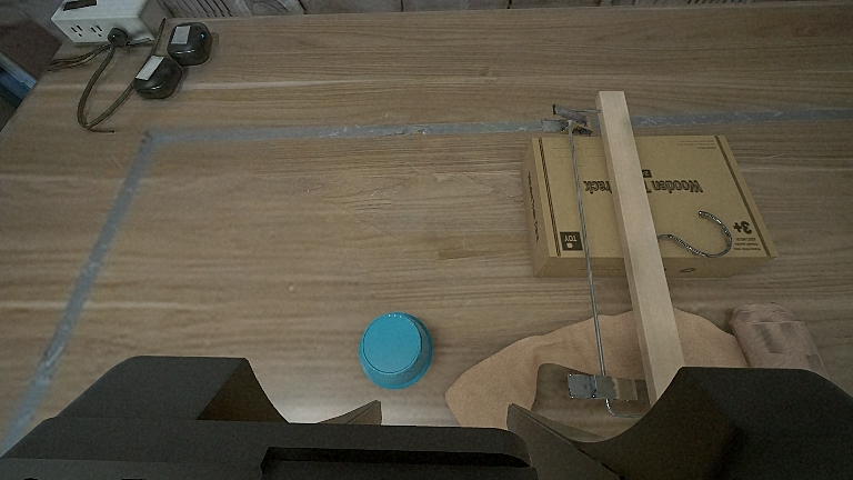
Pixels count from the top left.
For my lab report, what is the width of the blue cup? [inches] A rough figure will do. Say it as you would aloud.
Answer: three inches
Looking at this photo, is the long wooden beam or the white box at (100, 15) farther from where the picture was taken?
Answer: the white box
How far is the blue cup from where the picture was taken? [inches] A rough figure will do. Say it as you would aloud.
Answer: twelve inches
